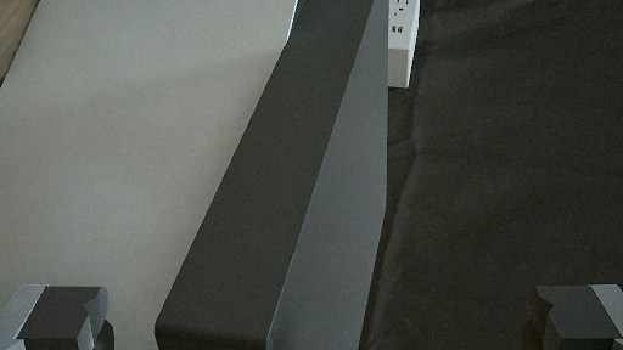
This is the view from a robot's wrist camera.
<question>Would a 4.5 centimeters advance of the TCP along its approach vector fall short of pixel (308, 181)?
A. Yes
B. No</question>
<answer>B</answer>
<question>What does the arm have to do, in the gripper's frame, to bring its fingertips to pixel (321, 218)? Roughly is fine.</question>
<answer>0 centimeters right / 0 centimeters up / 3 centimeters forward</answer>
<question>How big is the gap between the gripper tips and pixel (306, 167)? Roughly is fine.</question>
<answer>4 centimeters</answer>
<question>Are you pointing at pixel (308, 181) closely enough that the miss is under 3 centimeters?
A. No
B. Yes</question>
<answer>B</answer>
